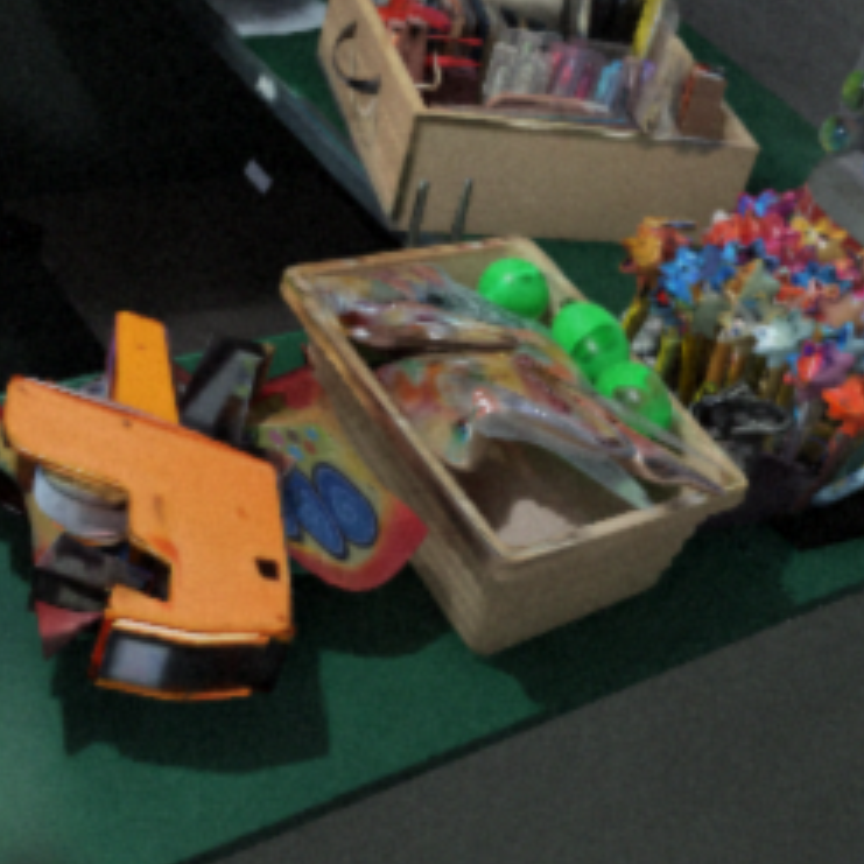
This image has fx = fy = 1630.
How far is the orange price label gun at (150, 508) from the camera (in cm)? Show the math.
Real size ~ 11.4 cm
Endpoints: (53, 522), (290, 488)
Apparent size = sqrt((290 - 53)**2 + (522 - 488)**2) = 239 px
Distance from the camera = focal length * real size / apparent size = 1630 * 11.4 / 239 = 77.7 cm
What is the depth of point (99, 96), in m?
1.93
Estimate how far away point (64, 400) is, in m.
0.81
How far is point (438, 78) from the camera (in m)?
1.19
